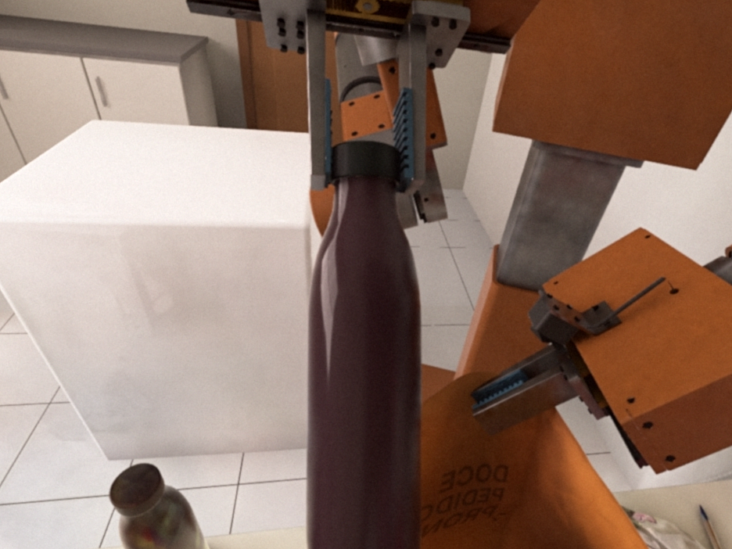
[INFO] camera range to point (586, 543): 10.0 inches.
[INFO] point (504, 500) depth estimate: 13.9 inches.
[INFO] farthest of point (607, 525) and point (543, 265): Point (543, 265).
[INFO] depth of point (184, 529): 13.6 inches.
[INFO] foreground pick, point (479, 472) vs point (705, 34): Point (479, 472).
